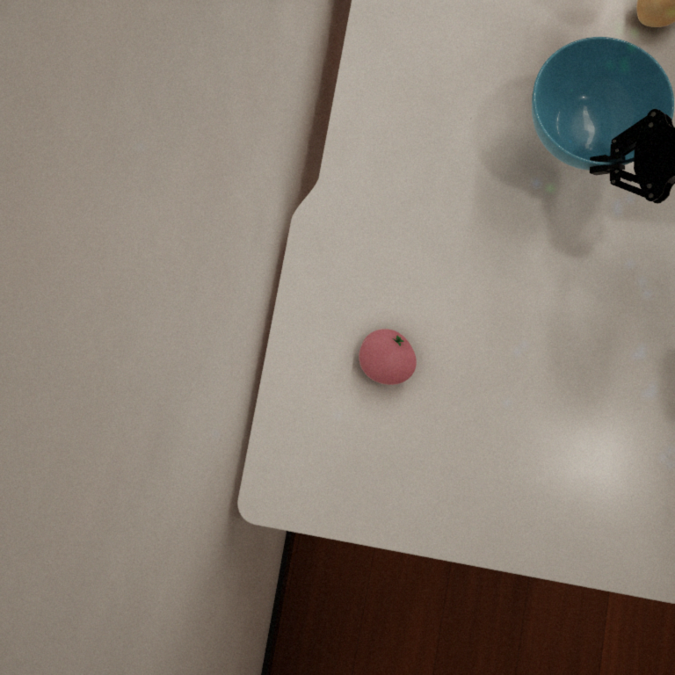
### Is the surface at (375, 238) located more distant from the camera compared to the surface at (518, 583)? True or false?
false

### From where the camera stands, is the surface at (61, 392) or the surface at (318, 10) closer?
the surface at (61, 392)

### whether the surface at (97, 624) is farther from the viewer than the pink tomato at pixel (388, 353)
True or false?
false

